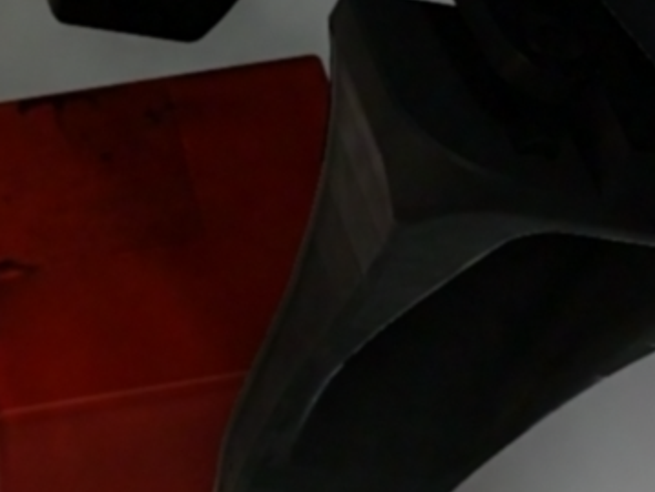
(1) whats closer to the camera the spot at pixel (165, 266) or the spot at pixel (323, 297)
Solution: The spot at pixel (323, 297) is nearer the lens.
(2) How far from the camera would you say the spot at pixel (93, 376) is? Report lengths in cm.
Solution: Depth: 39.2 centimeters.
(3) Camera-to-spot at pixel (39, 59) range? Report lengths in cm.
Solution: Estimated at 49.8 centimeters.
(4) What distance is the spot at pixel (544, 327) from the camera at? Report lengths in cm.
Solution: It's about 36.6 centimeters away.
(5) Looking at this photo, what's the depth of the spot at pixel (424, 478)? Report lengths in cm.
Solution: The spot at pixel (424, 478) sits about 37.9 centimeters away.
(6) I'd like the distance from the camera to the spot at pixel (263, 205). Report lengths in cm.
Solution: 41.1 centimeters or so.
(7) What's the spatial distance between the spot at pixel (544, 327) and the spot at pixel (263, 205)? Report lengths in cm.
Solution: My estimate is 5.5 centimeters.
